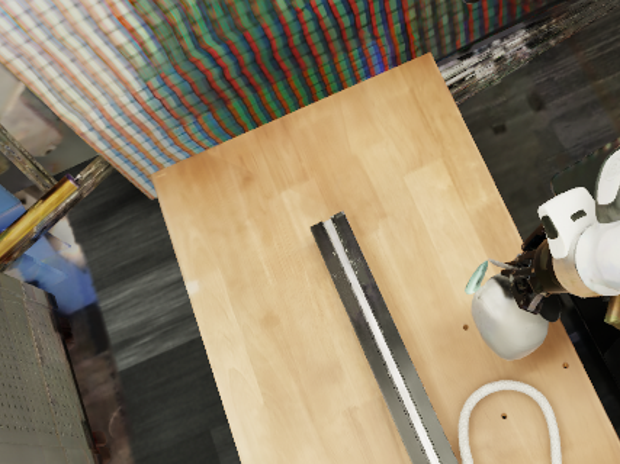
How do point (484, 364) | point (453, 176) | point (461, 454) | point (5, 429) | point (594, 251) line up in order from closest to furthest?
point (594, 251) < point (461, 454) < point (484, 364) < point (453, 176) < point (5, 429)

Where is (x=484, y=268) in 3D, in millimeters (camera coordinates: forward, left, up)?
(1138, -245, -52)

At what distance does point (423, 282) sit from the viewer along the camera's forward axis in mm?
1428

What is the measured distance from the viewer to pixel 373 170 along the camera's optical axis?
4.957ft

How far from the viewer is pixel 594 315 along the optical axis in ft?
6.395

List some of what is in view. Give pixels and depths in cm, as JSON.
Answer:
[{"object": "white rope", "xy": [503, 383], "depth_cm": 133.3}, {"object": "long black beam", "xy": [392, 371], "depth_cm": 134.5}, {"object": "rounded white headgear", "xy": [526, 328], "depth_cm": 114.3}]

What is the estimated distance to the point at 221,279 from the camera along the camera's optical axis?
1512 millimetres

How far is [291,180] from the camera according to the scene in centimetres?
154.1

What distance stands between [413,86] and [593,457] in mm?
734

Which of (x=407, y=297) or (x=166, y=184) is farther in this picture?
(x=166, y=184)

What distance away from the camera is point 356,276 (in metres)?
1.397

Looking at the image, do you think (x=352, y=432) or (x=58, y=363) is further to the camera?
(x=58, y=363)

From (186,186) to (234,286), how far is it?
0.232 m

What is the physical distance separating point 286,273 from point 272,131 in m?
0.290

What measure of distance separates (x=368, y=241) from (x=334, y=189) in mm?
123

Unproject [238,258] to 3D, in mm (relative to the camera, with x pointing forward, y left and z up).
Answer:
(1516, 133, -50)

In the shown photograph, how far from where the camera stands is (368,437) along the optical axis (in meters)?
1.369

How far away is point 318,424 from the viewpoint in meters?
1.393
